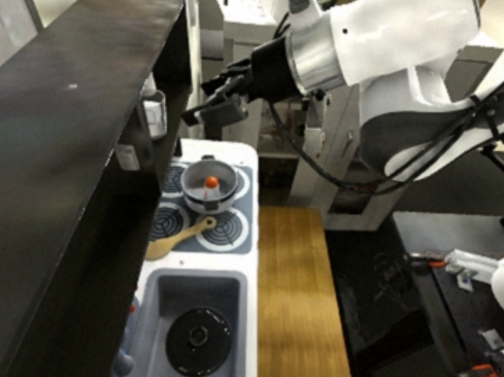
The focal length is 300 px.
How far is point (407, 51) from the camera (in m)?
0.295
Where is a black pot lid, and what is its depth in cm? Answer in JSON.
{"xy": [206, 354], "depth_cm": 52.7}
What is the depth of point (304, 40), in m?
0.320
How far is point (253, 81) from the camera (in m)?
0.371
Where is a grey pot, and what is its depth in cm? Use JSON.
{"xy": [200, 171], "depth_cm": 70.2}
